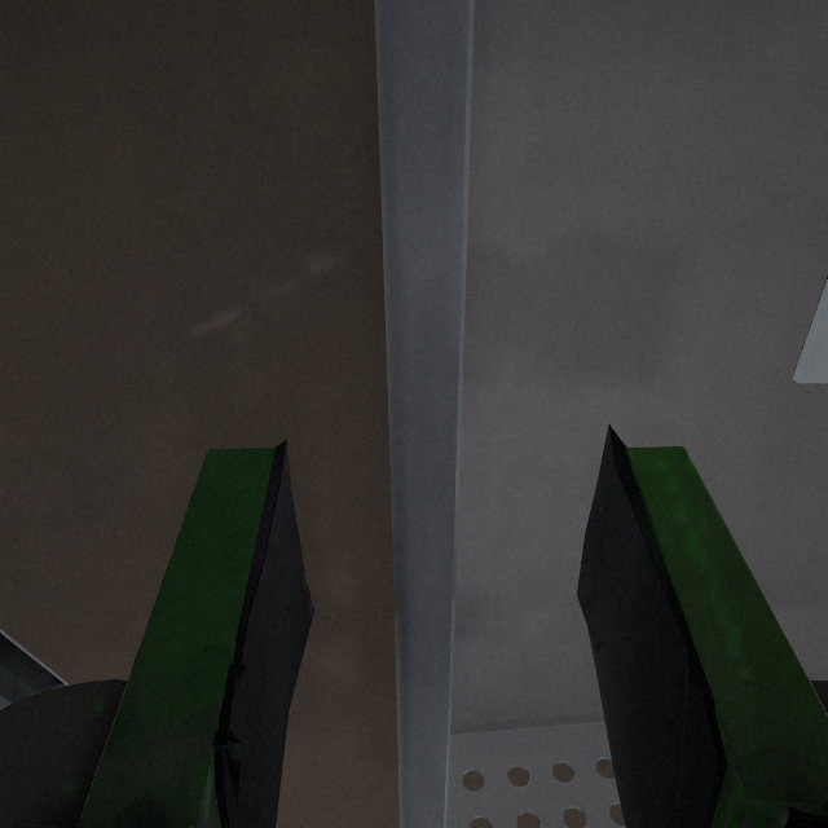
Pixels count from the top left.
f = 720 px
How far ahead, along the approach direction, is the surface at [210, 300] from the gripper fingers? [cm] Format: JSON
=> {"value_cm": 5.8}
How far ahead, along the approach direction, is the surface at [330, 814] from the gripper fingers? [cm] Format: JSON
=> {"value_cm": 5.9}
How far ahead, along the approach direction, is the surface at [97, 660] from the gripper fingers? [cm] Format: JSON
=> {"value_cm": 5.4}
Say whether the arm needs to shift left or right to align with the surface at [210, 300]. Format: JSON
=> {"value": "left"}
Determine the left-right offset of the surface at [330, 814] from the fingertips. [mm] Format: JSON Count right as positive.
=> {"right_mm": -29}
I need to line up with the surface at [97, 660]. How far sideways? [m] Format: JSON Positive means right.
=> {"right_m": -0.079}
